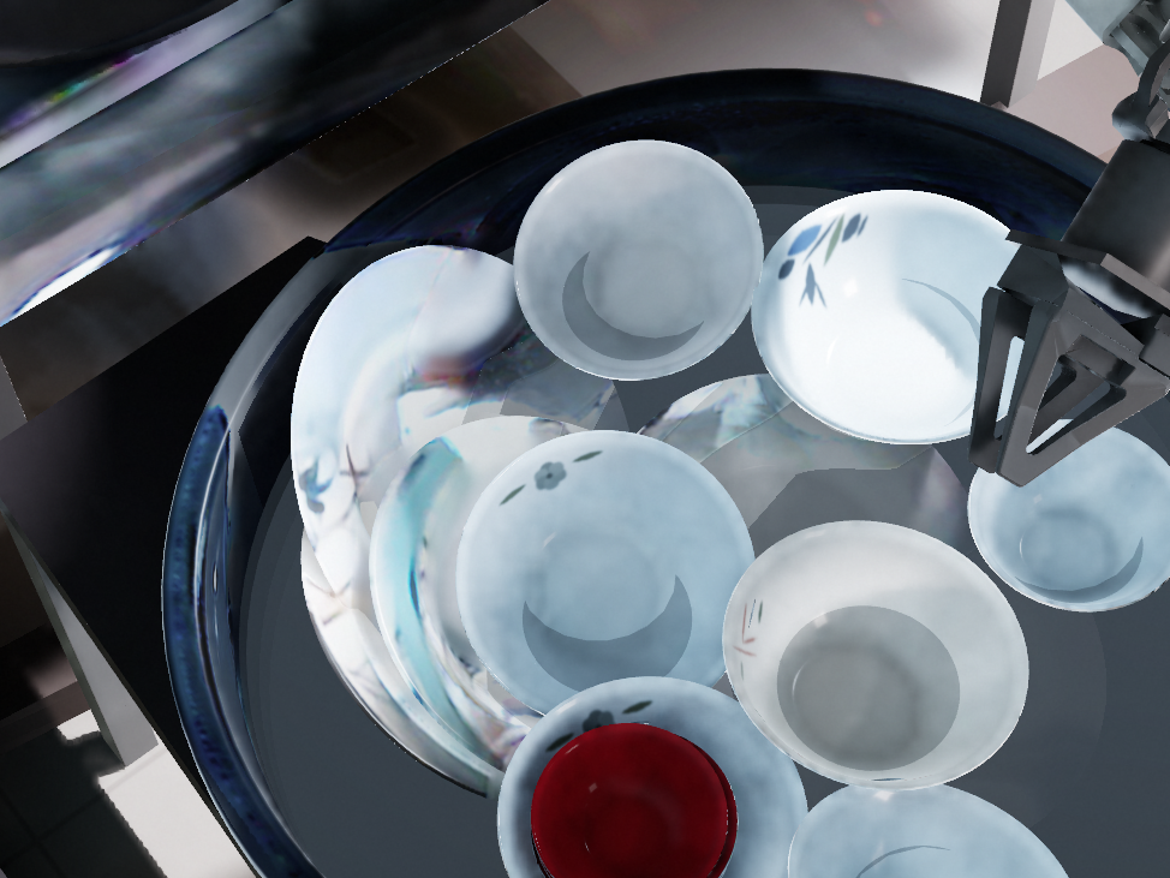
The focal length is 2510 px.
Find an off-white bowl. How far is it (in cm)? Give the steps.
Position in the image: (867, 571)
Edge pixels: (736, 585), (1015, 725)
Size in pixels = √((1015 − 736)² + (725 − 585)²) = 312 px
Physical size ≈ 15.0 cm
Distance from the camera = focal length × physical size / size in pixels = 2510 × 15.0 / 312 = 120.7 cm
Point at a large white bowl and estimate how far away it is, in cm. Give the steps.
Position in the image: (865, 356)
Edge pixels: (843, 431), (906, 189)
Size in pixels = √((906 − 843)² + (431 − 189)²) = 250 px
Physical size ≈ 13.9 cm
Distance from the camera = focal length × physical size / size in pixels = 2510 × 13.9 / 250 = 139.6 cm
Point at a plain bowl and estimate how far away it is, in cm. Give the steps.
Position in the image: (663, 220)
Edge pixels: (525, 316), (751, 203)
Size in pixels = √((751 − 525)² + (316 − 203)²) = 253 px
Physical size ≈ 13.6 cm
Distance from the camera = focal length × physical size / size in pixels = 2510 × 13.6 / 253 = 134.9 cm
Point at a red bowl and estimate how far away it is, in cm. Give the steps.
Position in the image: (636, 783)
Edge pixels: (530, 817), (727, 817)
Size in pixels = 727 − 530 = 197 px
Physical size ≈ 9.4 cm
Distance from the camera = focal length × physical size / size in pixels = 2510 × 9.4 / 197 = 119.8 cm
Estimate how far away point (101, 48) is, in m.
1.51
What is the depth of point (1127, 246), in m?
1.08
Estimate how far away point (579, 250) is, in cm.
140.0
